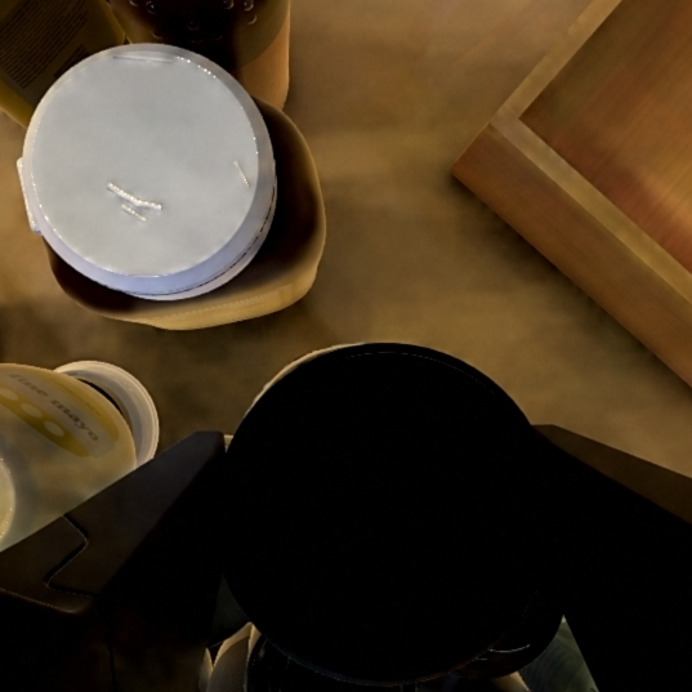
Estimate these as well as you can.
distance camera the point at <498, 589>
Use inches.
3.8 inches
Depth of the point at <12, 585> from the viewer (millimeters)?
60 millimeters
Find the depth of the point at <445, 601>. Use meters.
0.097 meters
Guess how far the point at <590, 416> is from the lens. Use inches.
12.5 inches
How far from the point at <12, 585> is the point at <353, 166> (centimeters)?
26.9 centimeters
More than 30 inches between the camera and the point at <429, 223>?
no
